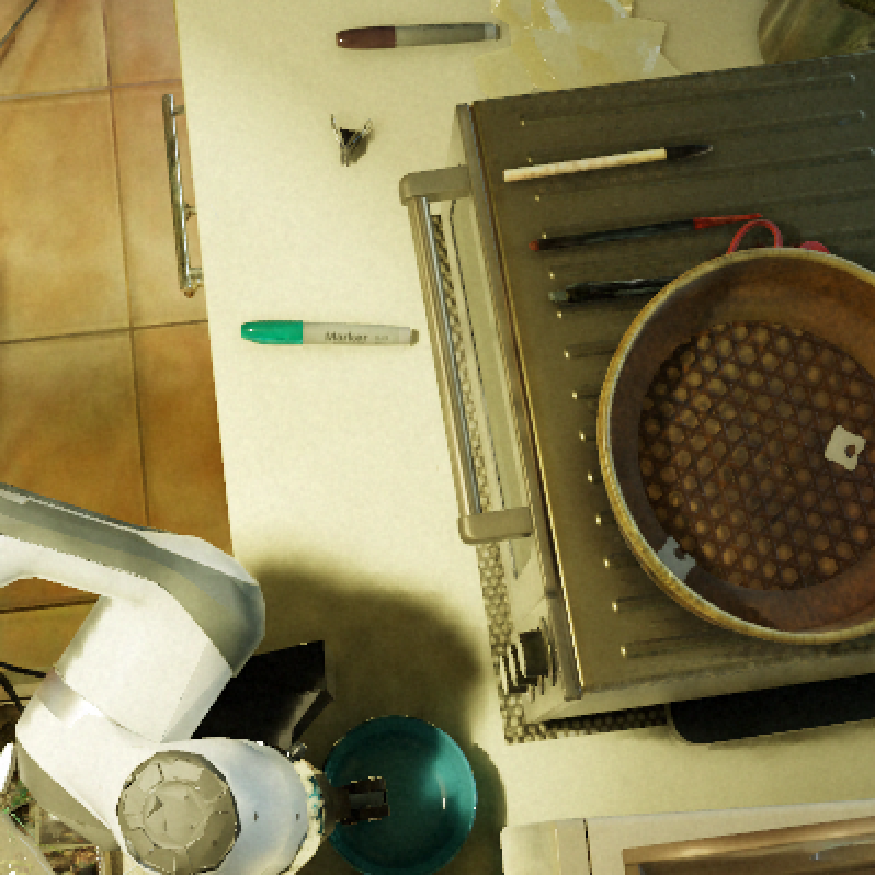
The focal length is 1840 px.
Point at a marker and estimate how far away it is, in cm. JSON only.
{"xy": [360, 40], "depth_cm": 156.9}
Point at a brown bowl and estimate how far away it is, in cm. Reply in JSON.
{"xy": [735, 332], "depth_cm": 122.0}
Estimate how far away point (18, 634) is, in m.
2.342
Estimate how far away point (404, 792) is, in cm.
137.8
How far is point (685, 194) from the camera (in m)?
1.276
